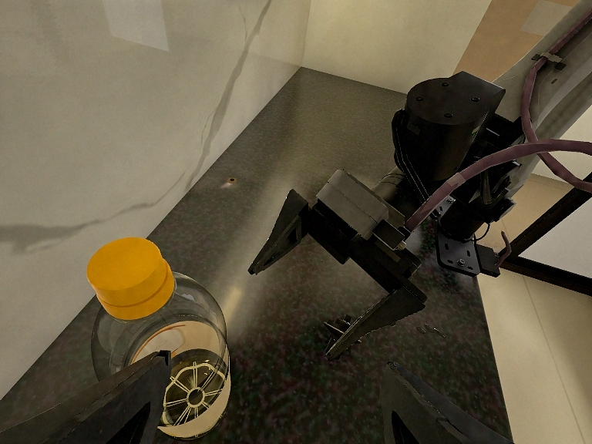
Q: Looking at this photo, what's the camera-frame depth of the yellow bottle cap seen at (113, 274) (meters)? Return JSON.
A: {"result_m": 0.115}
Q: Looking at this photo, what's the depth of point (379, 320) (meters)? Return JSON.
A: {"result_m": 0.203}
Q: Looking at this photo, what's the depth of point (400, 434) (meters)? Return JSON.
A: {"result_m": 0.078}
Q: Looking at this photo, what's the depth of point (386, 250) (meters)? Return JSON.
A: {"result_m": 0.216}
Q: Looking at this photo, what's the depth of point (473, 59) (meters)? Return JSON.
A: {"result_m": 1.219}
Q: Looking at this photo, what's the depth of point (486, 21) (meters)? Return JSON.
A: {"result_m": 1.124}
